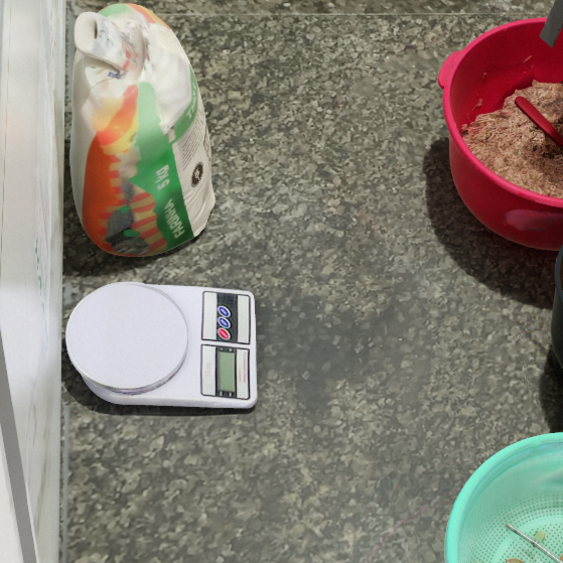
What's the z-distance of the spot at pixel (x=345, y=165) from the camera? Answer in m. Approximately 2.03 metres.
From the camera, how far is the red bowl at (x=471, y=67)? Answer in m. Approximately 1.97 metres.
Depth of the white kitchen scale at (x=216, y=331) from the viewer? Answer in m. Approximately 1.86 metres.
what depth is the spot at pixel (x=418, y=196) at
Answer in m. Approximately 2.01 metres.
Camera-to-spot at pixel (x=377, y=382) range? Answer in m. Approximately 1.86 metres.
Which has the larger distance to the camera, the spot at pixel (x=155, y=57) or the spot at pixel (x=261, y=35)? The spot at pixel (x=261, y=35).
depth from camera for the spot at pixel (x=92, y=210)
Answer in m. Approximately 1.88 metres.
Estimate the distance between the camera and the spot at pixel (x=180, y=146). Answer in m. Approximately 1.82 metres.
